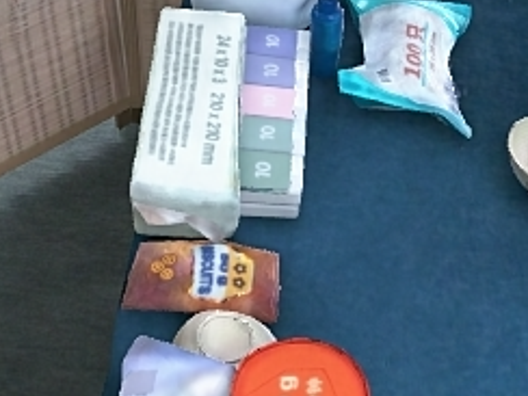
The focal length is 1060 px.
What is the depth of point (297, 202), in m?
1.147
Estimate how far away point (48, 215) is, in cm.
213.2
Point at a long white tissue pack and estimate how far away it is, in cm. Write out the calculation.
Position in the image: (198, 141)
Edges: (141, 123), (237, 125)
Span in the image = sqrt((237 - 141)^2 + (125 - 123)^2) = 96 px
Actual span: about 10.7 cm
Distance = focal length * actual span / span in the image = 1060 * 10.7 / 96 = 118.1 cm
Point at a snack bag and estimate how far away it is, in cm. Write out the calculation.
Position in the image: (172, 282)
Edges: (130, 270), (278, 284)
Span in the image = sqrt((278 - 130)^2 + (284 - 270)^2) = 149 px
Actual span: about 15.3 cm
Distance = focal length * actual span / span in the image = 1060 * 15.3 / 149 = 108.8 cm
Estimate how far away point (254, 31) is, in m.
1.336
